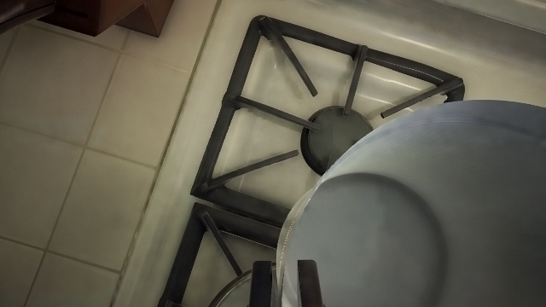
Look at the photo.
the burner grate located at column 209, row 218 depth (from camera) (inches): 18
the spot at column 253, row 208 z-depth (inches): 19
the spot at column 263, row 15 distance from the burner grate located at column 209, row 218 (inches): 10
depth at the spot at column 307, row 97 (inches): 21
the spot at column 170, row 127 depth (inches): 19
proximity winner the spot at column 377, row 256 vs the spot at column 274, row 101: spot at column 377, row 256
